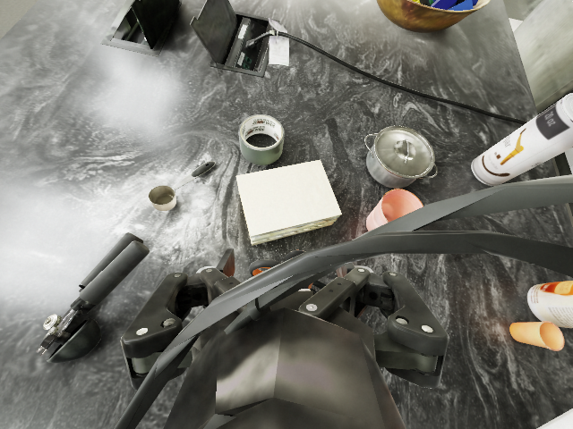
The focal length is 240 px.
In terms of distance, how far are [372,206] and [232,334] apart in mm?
447

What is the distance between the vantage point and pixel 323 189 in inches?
16.24

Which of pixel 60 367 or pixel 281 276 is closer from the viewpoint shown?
pixel 281 276

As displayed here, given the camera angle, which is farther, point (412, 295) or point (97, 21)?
point (97, 21)

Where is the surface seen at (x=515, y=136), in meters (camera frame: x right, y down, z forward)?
(0.429, -0.147, 0.445)

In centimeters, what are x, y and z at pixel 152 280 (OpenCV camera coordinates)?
(-21.8, 10.7, 38.7)

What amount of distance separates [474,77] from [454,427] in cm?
80.5

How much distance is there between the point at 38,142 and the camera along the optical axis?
0.456 meters

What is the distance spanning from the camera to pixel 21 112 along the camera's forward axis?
47.6cm

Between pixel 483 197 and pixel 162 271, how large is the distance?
435 mm

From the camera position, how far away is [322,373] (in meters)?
0.061

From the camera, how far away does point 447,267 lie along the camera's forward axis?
1.462ft

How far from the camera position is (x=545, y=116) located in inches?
15.64

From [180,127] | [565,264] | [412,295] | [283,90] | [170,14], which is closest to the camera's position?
[565,264]

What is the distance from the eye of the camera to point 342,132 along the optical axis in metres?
0.538

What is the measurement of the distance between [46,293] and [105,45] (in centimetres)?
56.3

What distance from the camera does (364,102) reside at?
0.579 metres
